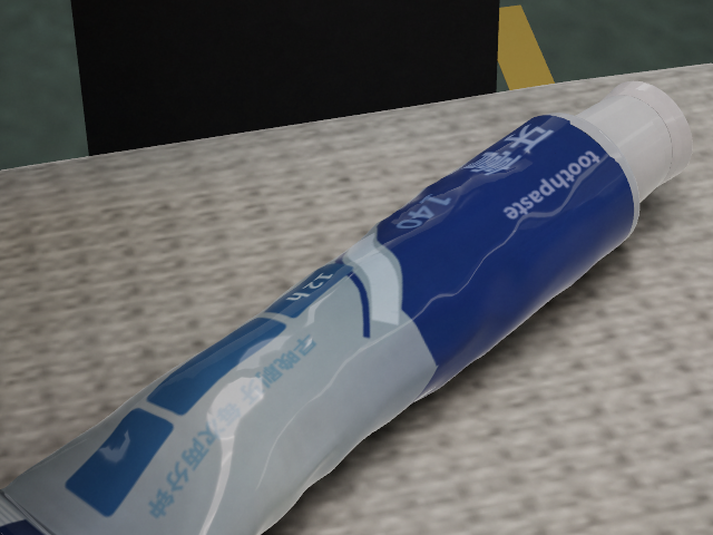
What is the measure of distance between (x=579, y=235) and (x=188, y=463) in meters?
0.111

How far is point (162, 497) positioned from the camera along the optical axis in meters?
0.383

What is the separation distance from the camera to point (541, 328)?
0.455m

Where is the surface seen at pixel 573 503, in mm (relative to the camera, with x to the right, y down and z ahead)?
(45, 49, 410)

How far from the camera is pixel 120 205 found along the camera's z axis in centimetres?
49.6

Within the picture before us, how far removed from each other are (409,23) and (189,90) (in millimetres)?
76

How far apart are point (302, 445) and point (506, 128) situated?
0.155 m

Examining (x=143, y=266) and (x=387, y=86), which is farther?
(x=387, y=86)

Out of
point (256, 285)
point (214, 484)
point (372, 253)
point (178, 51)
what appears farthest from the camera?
point (178, 51)

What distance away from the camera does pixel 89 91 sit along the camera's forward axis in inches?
25.29

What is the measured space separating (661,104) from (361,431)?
124mm

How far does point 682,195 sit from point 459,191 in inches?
3.29

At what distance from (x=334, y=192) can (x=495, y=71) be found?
181mm

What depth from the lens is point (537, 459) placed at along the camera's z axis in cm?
42.1

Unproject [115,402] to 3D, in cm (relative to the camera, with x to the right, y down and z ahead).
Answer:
(-5.4, 3.0, 43.7)

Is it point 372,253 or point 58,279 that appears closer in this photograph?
point 372,253

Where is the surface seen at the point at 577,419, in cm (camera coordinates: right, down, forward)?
(4.9, 3.3, 43.1)

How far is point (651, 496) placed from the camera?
41.1 centimetres

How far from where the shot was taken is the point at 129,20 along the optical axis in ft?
2.063

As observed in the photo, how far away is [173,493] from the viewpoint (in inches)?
15.08

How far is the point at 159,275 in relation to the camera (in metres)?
0.473

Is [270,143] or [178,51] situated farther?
[178,51]

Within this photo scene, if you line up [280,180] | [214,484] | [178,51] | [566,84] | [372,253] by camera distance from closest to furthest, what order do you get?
[214,484]
[372,253]
[280,180]
[566,84]
[178,51]
